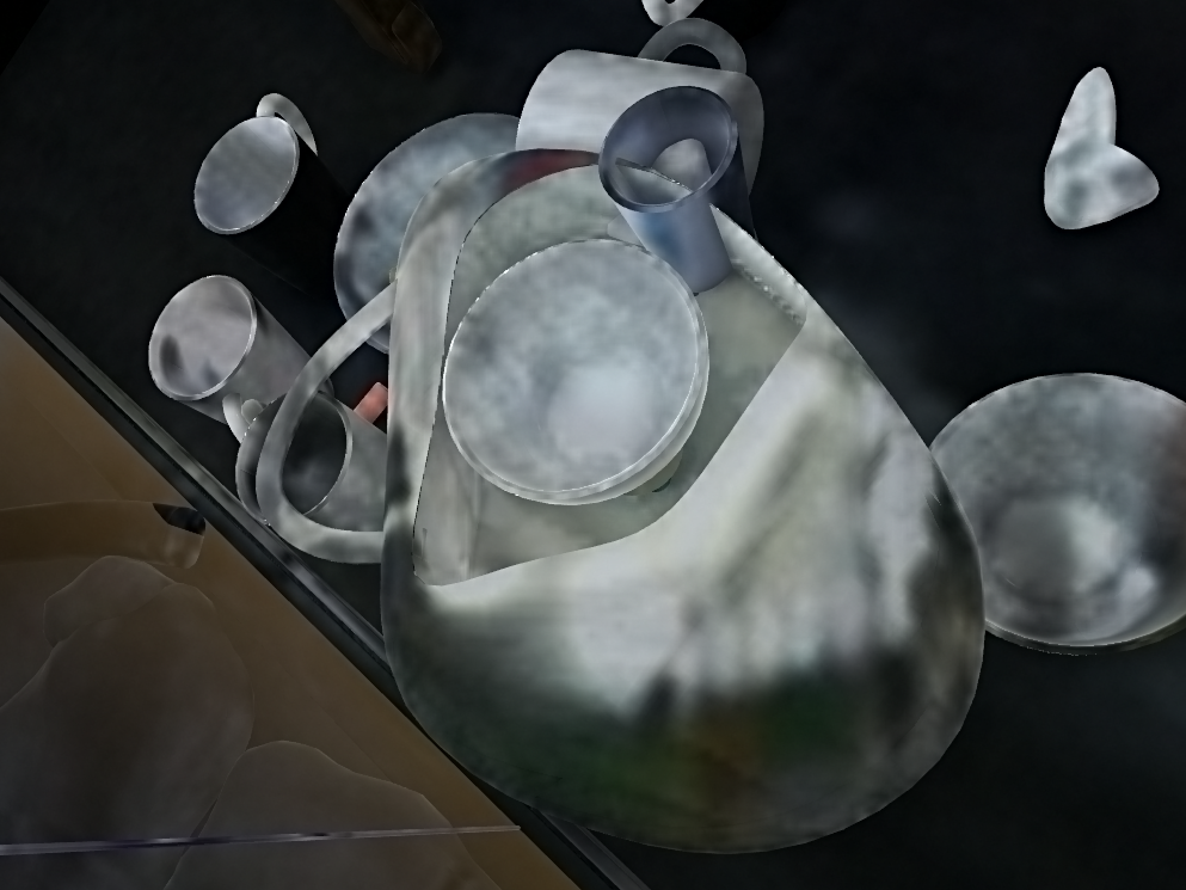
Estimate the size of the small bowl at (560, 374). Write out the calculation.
Actual size ≈ 12.2 cm
Opposite edges: (444, 372), (708, 372)
Size in pixels = 708 - 444 = 264 px
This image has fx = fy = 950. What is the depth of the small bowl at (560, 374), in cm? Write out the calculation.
Distance = focal length · actual size / size in pixels = 950 · 12.2 / 264 = 43.9 cm
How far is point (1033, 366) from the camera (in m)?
0.541
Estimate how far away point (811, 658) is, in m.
0.369
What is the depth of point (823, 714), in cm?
37.3
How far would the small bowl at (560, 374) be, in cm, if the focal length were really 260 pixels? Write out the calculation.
Distance = focal length · actual size / size in pixels = 260 · 12.2 / 264 = 12.0 cm
